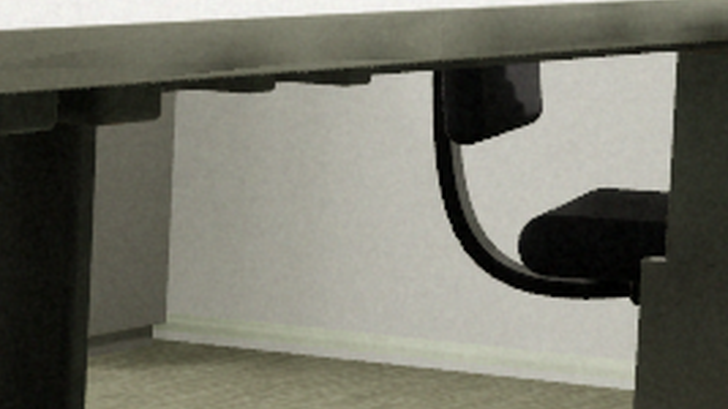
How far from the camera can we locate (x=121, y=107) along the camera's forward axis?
249.2 centimetres

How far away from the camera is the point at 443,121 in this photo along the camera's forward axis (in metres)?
4.863

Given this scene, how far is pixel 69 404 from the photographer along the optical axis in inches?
99.49

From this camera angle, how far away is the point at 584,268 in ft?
15.240

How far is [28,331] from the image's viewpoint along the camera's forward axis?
2.531 meters

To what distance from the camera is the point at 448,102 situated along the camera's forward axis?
4.687 m
